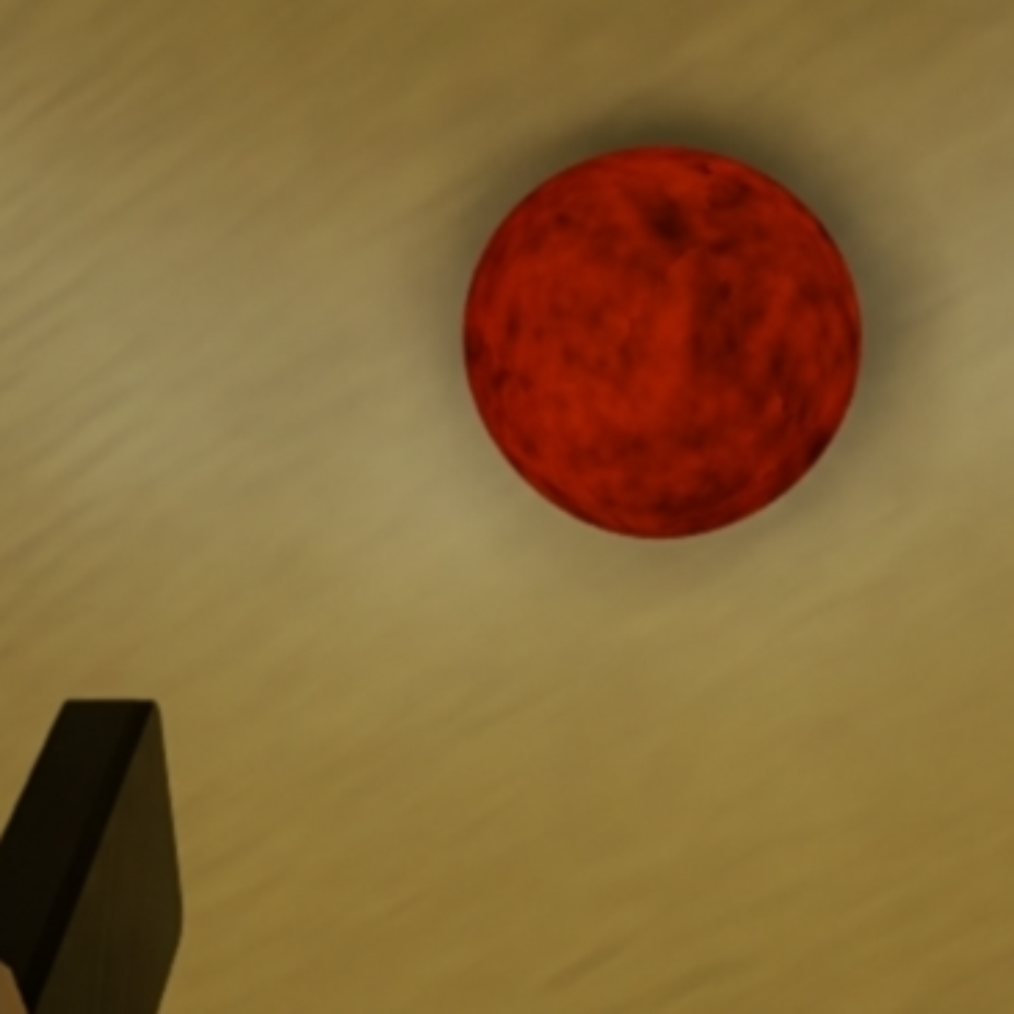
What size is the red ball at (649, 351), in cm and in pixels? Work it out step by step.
Real size ≈ 4.2 cm
Edges: (522, 479), (800, 200)
Size in pixels = √((800 − 522)² + (479 − 200)²) = 394 px
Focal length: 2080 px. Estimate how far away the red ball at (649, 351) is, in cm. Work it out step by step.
Depth = focal length × real size / size in pixels = 2080 × 4.2 / 394 = 22.2 cm
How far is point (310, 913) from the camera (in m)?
0.28
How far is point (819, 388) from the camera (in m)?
0.22
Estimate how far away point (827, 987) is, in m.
0.28
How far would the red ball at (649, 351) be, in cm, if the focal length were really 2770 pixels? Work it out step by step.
Depth = focal length × real size / size in pixels = 2770 × 4.2 / 394 = 29.5 cm
